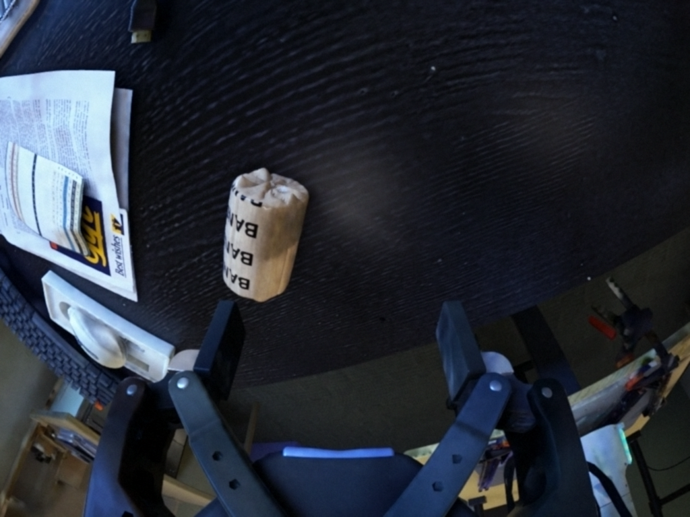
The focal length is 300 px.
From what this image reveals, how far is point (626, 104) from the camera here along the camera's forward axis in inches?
5.78

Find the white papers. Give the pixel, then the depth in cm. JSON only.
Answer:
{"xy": [47, 116], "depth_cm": 15.6}

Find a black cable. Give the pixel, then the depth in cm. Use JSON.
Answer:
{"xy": [141, 14], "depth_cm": 11.9}

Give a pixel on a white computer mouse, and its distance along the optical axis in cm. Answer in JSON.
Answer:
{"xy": [102, 338], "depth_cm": 27.1}

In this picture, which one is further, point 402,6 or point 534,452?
point 402,6

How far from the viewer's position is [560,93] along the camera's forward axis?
155 millimetres

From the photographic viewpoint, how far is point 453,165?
0.193 meters

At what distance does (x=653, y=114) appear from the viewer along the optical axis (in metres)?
0.145

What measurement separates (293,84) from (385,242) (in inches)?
5.16

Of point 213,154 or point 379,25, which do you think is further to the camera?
point 213,154

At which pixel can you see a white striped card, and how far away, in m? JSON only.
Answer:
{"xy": [30, 198], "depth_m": 0.192}

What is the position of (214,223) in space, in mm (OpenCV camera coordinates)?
(-103, -27, 224)

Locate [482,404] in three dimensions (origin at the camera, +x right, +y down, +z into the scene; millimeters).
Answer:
(41, 44, 77)

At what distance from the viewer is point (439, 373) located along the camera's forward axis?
1532 millimetres

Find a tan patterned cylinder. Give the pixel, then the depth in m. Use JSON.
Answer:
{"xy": [247, 264], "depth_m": 0.185}

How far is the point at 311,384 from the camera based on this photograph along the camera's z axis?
160.9 centimetres

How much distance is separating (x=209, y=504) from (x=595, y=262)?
34.2 cm

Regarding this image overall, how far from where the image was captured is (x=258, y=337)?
0.298 meters

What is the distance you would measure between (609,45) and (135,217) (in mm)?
410

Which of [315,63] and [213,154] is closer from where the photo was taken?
[315,63]

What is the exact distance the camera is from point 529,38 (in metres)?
0.136

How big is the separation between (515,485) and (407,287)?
1.008 metres

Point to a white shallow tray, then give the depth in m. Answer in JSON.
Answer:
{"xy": [64, 297], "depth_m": 0.265}
